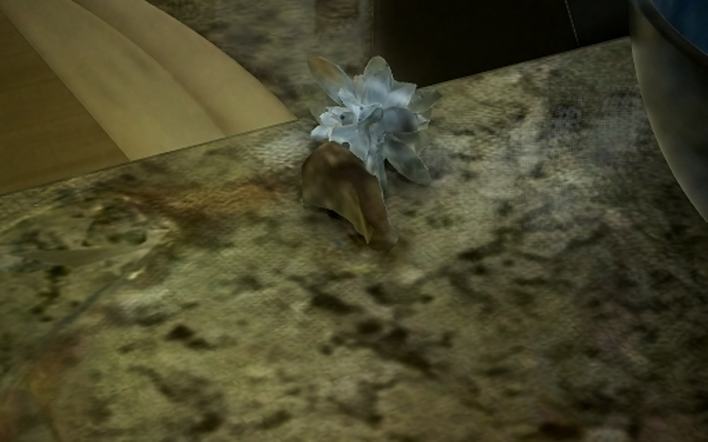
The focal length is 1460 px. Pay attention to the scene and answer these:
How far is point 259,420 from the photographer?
0.287 meters

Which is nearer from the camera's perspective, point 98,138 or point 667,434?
point 667,434

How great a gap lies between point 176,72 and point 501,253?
33.1 centimetres

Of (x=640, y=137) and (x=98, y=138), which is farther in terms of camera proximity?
(x=98, y=138)

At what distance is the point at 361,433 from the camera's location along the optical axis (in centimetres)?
28.4

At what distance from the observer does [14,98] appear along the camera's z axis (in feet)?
1.920

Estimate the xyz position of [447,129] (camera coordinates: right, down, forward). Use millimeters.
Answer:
(25, -24, 388)

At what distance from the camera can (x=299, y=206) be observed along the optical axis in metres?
0.356

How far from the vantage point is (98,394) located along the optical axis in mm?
295

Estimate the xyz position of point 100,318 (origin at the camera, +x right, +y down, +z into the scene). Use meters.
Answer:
(-0.055, 0.021, 0.317)

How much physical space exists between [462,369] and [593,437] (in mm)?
32

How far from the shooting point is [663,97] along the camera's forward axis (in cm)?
29.4

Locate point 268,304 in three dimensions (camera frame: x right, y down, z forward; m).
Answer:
(-0.019, 0.018, 0.321)

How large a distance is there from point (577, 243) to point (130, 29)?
1.263ft

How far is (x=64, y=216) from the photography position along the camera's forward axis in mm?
354

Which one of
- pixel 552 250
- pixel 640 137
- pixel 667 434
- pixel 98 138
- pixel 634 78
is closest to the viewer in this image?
pixel 667 434

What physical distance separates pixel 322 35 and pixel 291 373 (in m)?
0.427

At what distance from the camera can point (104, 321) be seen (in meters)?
0.317

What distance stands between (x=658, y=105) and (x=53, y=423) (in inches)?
5.40

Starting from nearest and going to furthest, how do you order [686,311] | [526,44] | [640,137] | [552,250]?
[686,311]
[552,250]
[640,137]
[526,44]

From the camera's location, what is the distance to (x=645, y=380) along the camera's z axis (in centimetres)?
29.6

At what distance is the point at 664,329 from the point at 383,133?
87 mm

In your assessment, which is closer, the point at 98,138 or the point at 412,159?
the point at 412,159
